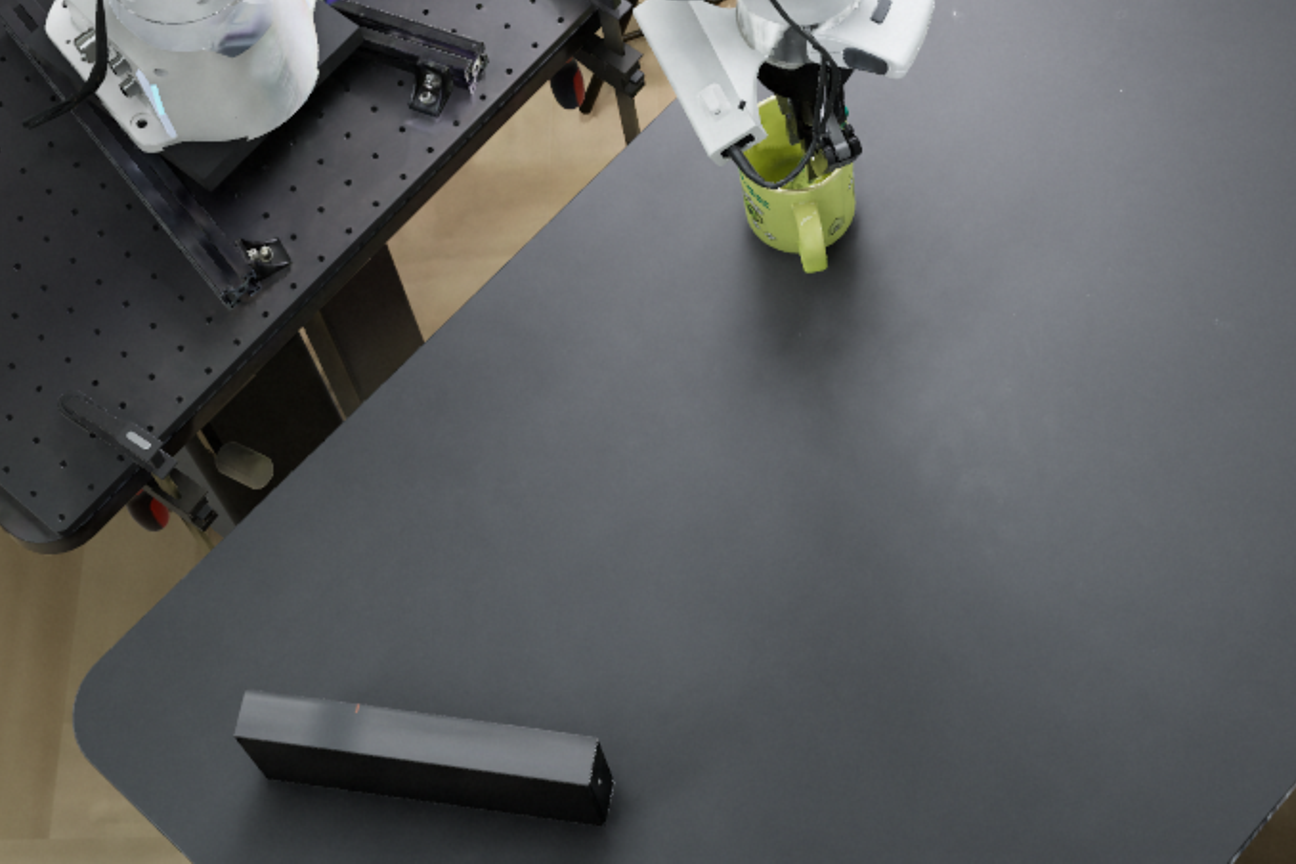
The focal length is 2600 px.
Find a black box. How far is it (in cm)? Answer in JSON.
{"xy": [496, 752], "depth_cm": 171.5}
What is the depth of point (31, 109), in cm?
204.9
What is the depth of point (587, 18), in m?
2.057
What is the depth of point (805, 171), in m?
1.909
